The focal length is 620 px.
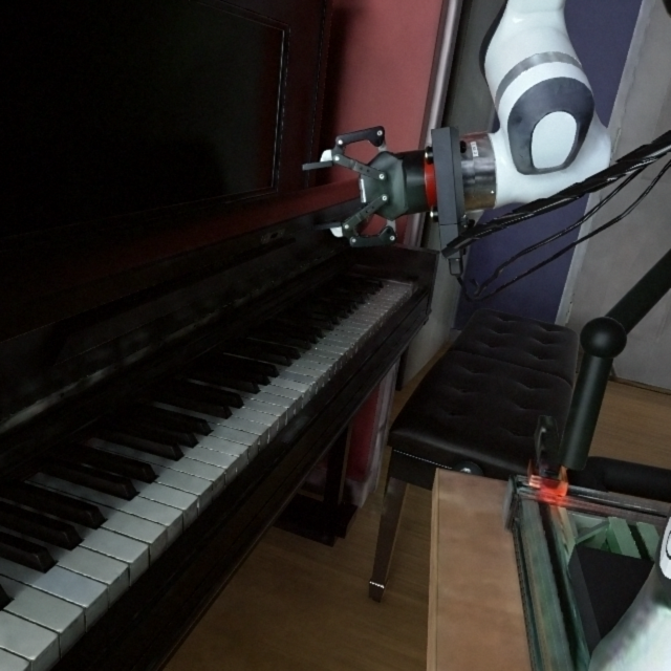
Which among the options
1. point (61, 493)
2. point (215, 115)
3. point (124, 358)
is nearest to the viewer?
point (61, 493)

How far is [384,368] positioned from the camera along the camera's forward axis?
1041 millimetres

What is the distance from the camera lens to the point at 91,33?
718 millimetres

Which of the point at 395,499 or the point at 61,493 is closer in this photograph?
the point at 61,493

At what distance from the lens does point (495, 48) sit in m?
0.690

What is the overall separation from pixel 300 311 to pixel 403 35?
767mm

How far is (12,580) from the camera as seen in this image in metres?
0.436

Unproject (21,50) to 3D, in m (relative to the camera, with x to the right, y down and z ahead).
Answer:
(-0.322, -0.292, 0.636)

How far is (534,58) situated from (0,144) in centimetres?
55.6

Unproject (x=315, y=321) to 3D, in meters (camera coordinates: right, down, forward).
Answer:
(-0.032, -0.022, 0.980)

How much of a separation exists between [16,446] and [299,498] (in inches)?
46.95

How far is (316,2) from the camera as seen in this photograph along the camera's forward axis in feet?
4.030

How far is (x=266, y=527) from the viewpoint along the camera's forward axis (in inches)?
25.87

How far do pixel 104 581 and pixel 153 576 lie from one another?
4.5cm

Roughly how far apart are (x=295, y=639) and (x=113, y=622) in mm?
1013

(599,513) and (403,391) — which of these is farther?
(403,391)

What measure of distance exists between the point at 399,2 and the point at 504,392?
2.994 feet

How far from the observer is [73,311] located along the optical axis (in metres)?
0.391

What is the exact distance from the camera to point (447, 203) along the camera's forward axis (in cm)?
66.3

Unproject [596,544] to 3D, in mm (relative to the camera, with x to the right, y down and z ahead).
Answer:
(226, 182, 538)

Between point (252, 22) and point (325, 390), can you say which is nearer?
point (325, 390)

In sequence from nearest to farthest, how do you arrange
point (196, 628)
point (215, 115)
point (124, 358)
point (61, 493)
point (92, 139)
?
point (61, 493) < point (124, 358) < point (92, 139) < point (215, 115) < point (196, 628)

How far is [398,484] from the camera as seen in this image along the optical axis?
1.338 metres
